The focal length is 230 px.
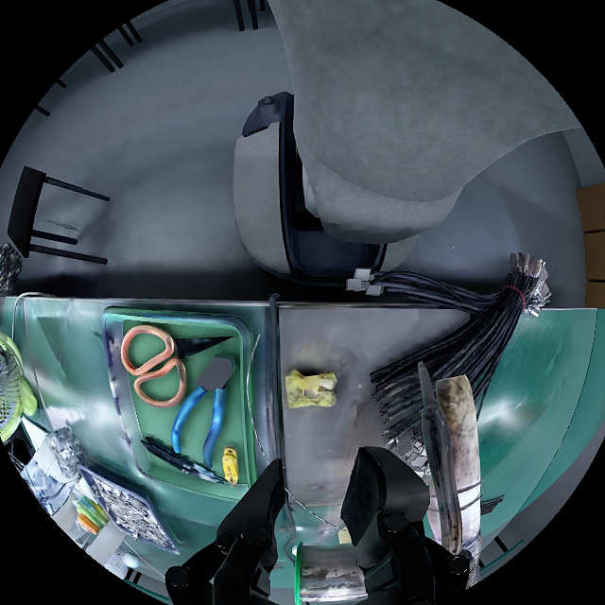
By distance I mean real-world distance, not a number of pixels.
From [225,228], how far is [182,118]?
30.52 inches

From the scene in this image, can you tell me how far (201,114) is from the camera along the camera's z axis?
85.3 cm

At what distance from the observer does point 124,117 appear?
0.814m

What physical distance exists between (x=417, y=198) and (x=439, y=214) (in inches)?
2.22

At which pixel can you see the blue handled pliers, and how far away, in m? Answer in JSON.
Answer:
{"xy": [221, 363], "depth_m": 0.180}

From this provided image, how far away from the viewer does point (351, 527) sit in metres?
0.071

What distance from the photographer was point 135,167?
0.861 m

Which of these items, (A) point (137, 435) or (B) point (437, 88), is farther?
(A) point (137, 435)

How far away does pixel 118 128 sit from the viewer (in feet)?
2.692

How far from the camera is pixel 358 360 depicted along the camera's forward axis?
19.4 centimetres

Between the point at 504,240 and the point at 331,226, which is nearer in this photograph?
the point at 331,226

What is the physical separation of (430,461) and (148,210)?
1274 millimetres

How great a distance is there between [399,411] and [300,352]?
0.353ft

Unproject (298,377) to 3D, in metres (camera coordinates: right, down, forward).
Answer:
(-0.004, 0.062, 0.182)

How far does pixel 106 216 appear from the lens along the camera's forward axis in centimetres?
87.5

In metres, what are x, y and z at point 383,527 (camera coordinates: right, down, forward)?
(0.025, 0.069, 0.042)

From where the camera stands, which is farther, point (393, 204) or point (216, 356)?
point (393, 204)

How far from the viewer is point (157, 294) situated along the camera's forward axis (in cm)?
92.4

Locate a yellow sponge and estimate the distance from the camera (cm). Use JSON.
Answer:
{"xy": [298, 388], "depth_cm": 18.0}

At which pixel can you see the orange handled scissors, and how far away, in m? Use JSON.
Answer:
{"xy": [203, 344], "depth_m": 0.185}
